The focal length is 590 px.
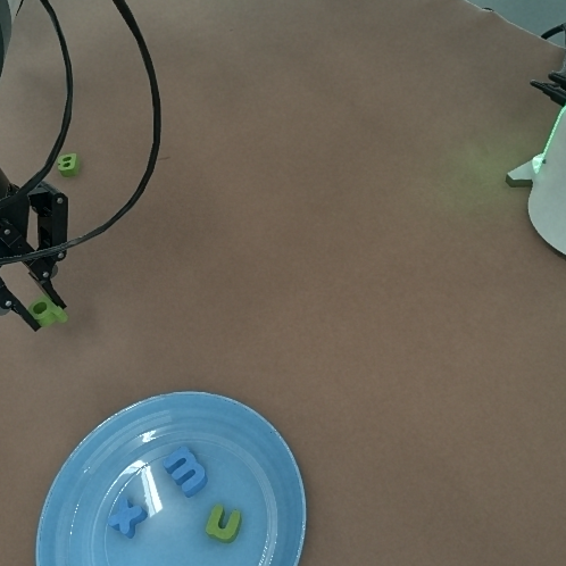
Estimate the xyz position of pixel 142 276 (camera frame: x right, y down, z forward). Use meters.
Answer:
(-0.148, -0.006, 0.613)

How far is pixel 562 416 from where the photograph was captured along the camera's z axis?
46.5cm

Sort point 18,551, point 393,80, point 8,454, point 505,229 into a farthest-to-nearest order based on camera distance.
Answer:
point 393,80 > point 505,229 > point 8,454 > point 18,551

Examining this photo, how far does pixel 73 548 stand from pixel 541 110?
660mm

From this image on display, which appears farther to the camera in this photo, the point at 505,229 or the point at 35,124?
the point at 35,124

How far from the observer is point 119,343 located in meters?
0.562

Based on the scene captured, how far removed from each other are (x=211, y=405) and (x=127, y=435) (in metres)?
0.076

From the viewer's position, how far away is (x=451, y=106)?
2.376 feet

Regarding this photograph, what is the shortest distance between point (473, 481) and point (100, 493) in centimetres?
29.0

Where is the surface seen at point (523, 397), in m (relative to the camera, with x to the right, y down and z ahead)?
(0.192, 0.092, 0.478)

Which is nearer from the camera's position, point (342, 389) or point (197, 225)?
point (342, 389)

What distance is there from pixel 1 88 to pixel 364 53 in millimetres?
551

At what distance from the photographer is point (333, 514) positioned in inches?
17.22

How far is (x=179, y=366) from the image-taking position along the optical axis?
1.762ft

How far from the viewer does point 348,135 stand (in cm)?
71.5

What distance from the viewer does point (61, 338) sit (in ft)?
1.887

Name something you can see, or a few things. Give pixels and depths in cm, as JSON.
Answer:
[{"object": "green letter", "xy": [58, 315], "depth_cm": 48.3}, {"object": "blue letter", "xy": [182, 465], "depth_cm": 45.7}]

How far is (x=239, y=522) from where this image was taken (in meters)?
0.426
